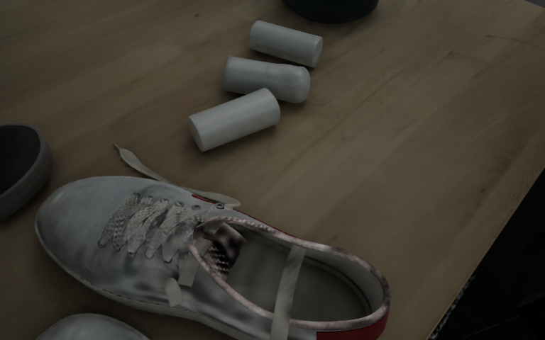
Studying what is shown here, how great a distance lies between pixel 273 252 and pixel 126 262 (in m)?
0.094

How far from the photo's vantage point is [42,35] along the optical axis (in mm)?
406

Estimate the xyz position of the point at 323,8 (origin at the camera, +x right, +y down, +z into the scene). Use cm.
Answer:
(6.4, -20.3, 42.6)

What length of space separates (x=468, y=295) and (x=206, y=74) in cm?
114.0

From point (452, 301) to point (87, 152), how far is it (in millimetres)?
320

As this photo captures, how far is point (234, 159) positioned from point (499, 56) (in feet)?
1.182

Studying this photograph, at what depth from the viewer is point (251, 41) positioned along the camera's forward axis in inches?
15.23

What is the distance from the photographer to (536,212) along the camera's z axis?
4.273 feet

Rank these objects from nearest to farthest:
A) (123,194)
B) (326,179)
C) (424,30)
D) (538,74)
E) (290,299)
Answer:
(290,299), (123,194), (326,179), (538,74), (424,30)

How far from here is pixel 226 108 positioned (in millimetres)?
300

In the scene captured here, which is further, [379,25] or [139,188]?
[379,25]

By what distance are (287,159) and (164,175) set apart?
0.358 feet

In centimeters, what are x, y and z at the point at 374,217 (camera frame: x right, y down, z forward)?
(8.3, 3.9, 27.8)

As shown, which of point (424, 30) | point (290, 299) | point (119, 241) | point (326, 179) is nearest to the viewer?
point (290, 299)

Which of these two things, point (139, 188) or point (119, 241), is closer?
point (119, 241)

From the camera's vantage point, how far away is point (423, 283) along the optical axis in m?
0.247

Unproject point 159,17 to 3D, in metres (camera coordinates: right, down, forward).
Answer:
(-0.147, -0.199, 0.440)

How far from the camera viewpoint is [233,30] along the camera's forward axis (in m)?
0.429

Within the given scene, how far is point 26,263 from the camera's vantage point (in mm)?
244

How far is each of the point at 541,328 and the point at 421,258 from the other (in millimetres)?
201

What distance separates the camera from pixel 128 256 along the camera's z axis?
197 millimetres

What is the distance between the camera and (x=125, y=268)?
196 mm

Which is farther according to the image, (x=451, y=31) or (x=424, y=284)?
(x=451, y=31)
